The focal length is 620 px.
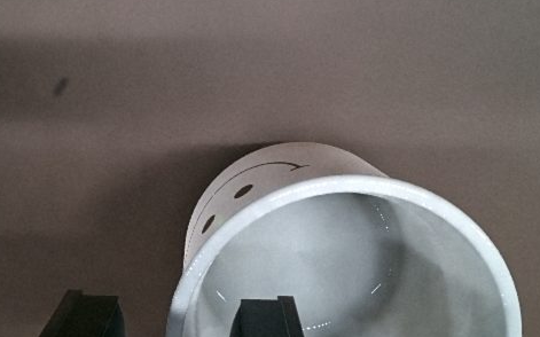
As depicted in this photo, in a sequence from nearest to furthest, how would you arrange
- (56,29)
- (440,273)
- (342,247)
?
(440,273), (56,29), (342,247)

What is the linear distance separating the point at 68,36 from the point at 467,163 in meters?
0.163

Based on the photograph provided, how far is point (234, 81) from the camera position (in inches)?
9.33

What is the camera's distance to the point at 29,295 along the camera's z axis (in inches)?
9.62

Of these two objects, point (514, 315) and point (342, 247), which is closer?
point (514, 315)

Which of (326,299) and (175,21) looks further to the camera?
(326,299)

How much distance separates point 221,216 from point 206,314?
61 millimetres

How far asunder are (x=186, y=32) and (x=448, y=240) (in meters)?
0.121

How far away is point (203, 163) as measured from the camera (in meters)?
0.242

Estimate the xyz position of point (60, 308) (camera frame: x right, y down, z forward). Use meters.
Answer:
(-0.054, 0.036, 0.156)

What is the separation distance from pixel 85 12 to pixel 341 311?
15.4cm

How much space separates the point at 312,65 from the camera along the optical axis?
9.42 inches

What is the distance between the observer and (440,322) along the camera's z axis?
0.205 meters

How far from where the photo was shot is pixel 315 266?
24.7cm

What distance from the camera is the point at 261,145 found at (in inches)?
9.57

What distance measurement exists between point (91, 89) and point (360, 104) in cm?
10.4

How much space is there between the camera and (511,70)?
249 mm

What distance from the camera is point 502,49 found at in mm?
247

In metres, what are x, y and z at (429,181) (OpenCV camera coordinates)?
(0.063, 0.005, 0.254)

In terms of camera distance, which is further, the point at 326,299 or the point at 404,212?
the point at 326,299

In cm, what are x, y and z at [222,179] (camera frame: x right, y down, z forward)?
(-1.7, 0.4, 22.1)

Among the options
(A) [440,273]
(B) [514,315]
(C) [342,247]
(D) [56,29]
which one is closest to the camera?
(B) [514,315]
